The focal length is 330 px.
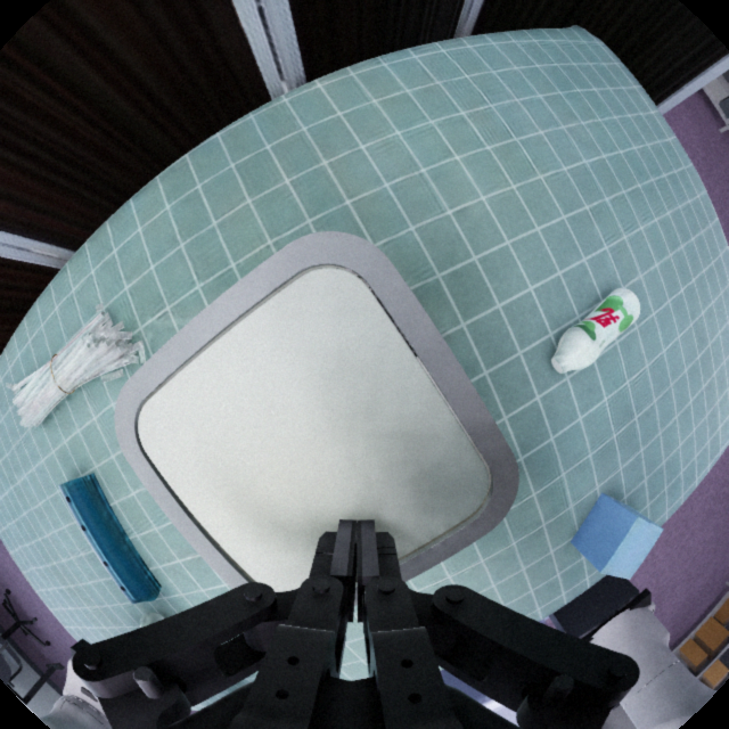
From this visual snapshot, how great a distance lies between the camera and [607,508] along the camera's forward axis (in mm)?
274

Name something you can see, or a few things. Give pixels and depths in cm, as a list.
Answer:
- white bin (308, 441): 11.7 cm
- blue cube block (611, 526): 25.5 cm
- small white bottle (614, 317): 24.2 cm
- dark teal block (98, 507): 27.4 cm

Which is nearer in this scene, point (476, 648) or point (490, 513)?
point (476, 648)

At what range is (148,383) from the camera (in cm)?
11.4

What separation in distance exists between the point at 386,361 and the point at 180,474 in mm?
96

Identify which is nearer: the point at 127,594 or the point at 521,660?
the point at 521,660

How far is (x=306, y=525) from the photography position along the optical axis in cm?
12.1

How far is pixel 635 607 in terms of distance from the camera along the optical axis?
0.30m

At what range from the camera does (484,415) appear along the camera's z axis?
4.57 inches

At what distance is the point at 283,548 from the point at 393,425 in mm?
71

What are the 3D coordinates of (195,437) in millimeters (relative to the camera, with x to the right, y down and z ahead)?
(-66, 29, 116)

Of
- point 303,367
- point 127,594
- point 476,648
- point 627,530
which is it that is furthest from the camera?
point 127,594

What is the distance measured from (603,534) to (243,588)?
367 millimetres

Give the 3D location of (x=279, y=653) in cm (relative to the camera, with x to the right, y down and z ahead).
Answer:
(-1.7, 5.8, 4.8)

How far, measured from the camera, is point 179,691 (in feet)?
0.13

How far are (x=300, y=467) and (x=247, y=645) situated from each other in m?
0.07

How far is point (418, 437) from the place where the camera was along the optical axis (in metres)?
0.12

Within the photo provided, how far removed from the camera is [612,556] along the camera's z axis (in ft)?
0.76
